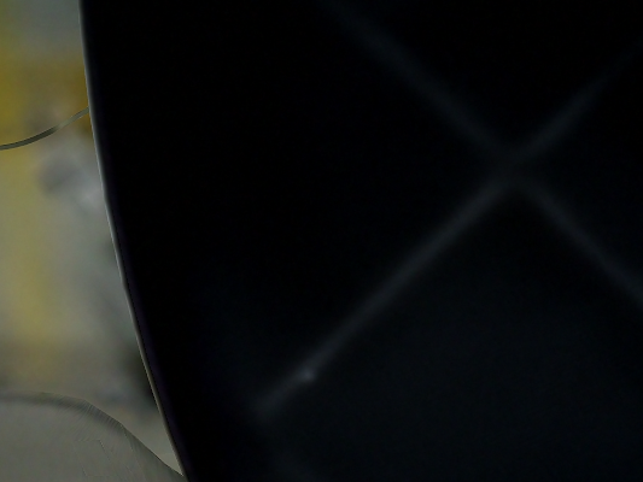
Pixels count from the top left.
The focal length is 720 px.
How far from the camera would you say the surface at (15, 444) is (inches)? 33.6 inches
Camera-wise, the surface at (123, 450) or the surface at (174, 460), which is closer? the surface at (123, 450)
Find which of the surface at (112, 445) and the surface at (142, 460) lies farther from the camera. the surface at (112, 445)
Depth to the surface at (33, 430), please. (in inches) 33.3 inches
Roughly how far is the surface at (123, 450) from the surface at (142, 460) in the actual scene (inches)? 2.8 inches
Does the surface at (80, 427) fall at a range of less than 50 inches from the camera? Write 1 for yes and 0 for no. 1
How distant is the surface at (80, 427) from the surface at (15, 444) (inches)? 5.7 inches
